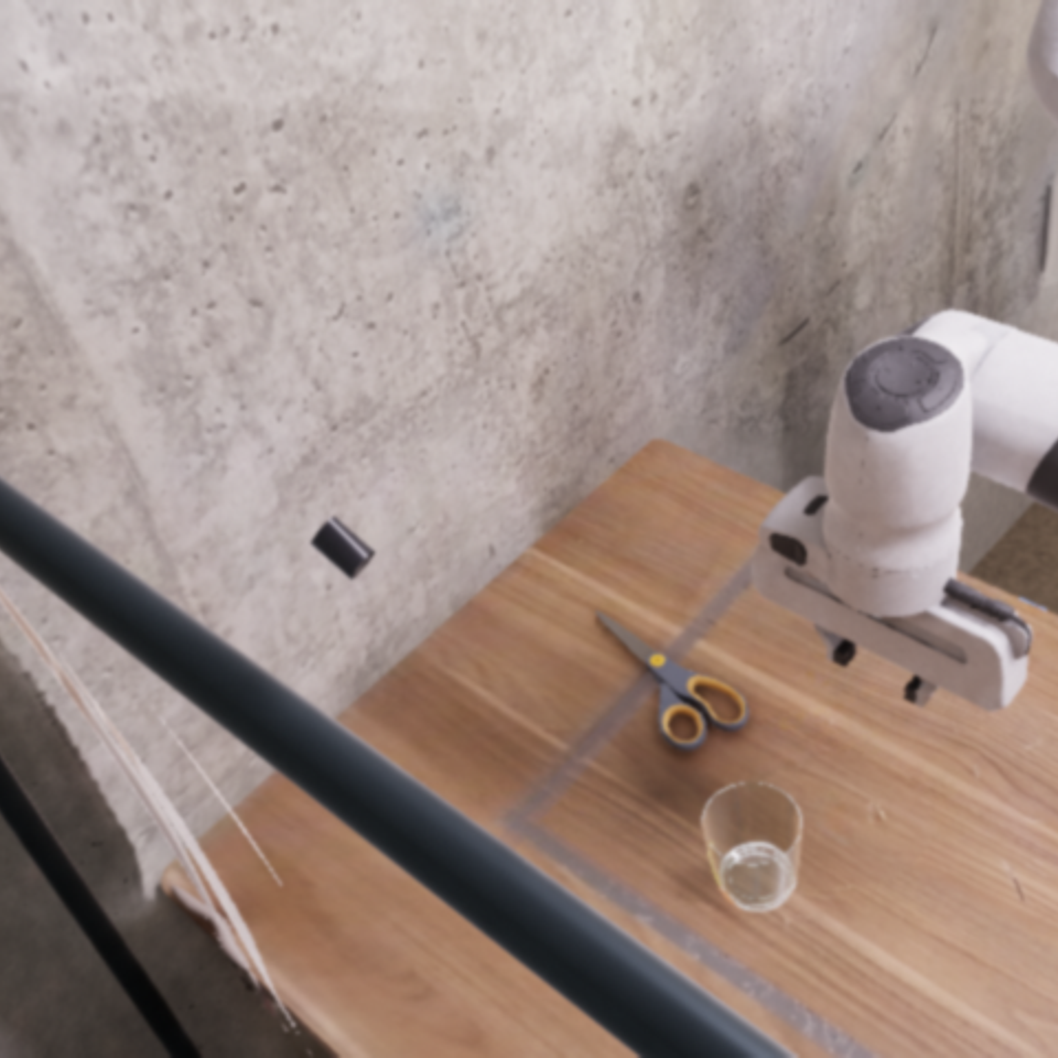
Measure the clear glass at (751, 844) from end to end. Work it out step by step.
Actual size ≈ 10.4 cm
Edge pixels: (751, 783), (751, 911)
Size in the image = 911 - 783 = 128 px
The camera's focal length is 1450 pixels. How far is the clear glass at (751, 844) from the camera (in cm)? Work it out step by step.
Distance = focal length * actual size / size in the image = 1450 * 10.4 / 128 = 117.8 cm
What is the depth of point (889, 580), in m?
0.944
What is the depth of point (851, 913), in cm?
116.9
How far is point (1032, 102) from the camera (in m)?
1.941
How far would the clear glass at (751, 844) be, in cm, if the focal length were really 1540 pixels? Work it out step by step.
Distance = focal length * actual size / size in the image = 1540 * 10.4 / 128 = 125.1 cm
